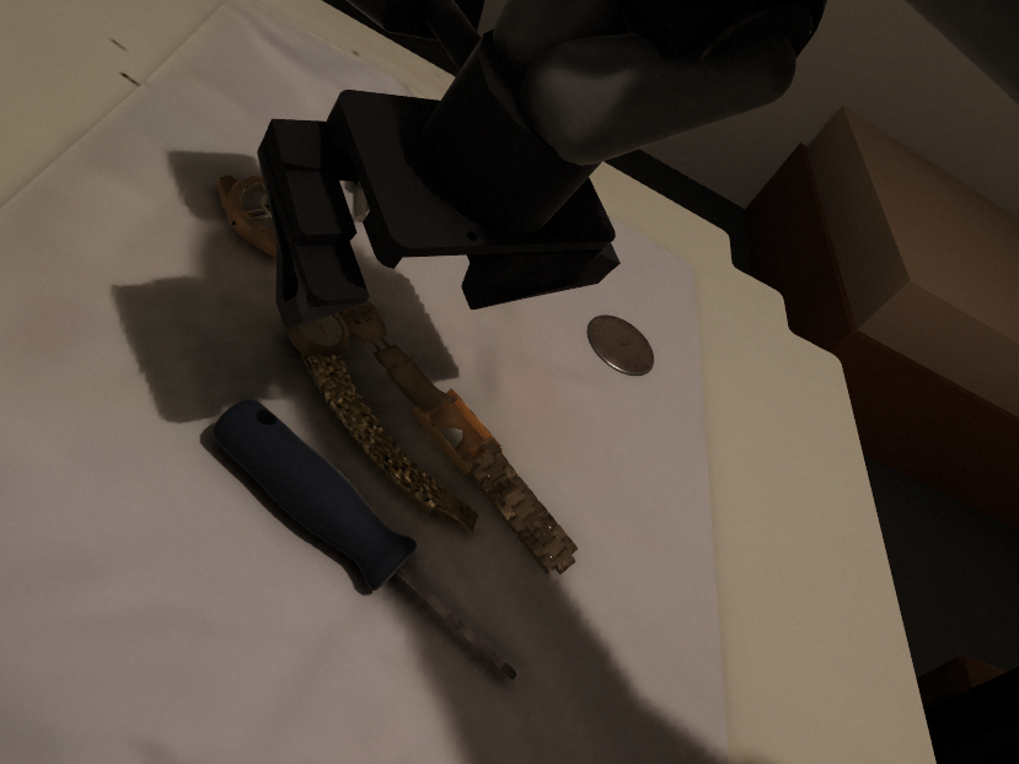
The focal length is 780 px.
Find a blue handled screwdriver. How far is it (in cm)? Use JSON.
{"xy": [359, 536], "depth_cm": 31.9}
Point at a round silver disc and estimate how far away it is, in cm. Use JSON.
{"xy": [613, 331], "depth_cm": 53.0}
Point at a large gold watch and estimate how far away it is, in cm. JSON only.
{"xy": [525, 505], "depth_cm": 39.2}
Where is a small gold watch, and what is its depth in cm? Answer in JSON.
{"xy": [317, 355], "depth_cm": 38.1}
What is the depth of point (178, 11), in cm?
52.4
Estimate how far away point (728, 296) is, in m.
0.66
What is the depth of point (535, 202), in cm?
26.9
